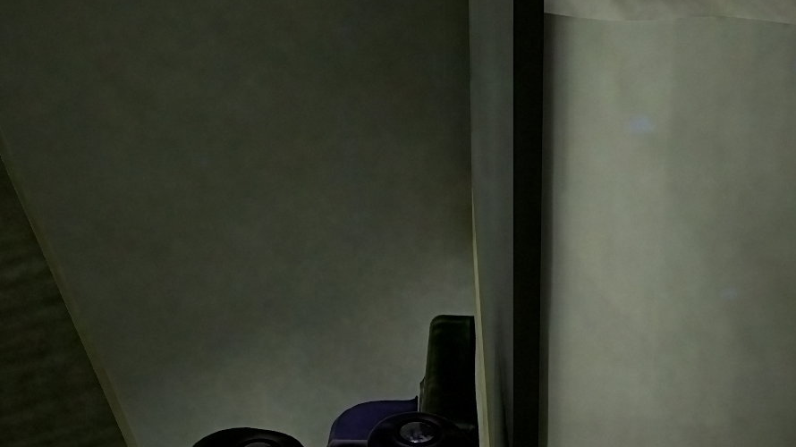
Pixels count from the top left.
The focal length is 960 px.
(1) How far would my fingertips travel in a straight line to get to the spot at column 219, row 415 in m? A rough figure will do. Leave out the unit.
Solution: 0.28
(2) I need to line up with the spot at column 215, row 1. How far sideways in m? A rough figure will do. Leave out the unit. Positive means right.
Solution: -0.12
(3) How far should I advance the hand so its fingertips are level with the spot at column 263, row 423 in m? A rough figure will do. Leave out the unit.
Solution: 0.21
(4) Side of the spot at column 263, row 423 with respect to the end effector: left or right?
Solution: left
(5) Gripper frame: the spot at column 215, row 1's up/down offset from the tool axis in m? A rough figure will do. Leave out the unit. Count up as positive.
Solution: 0.05
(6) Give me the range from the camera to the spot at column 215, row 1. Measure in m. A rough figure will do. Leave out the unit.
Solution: 0.34
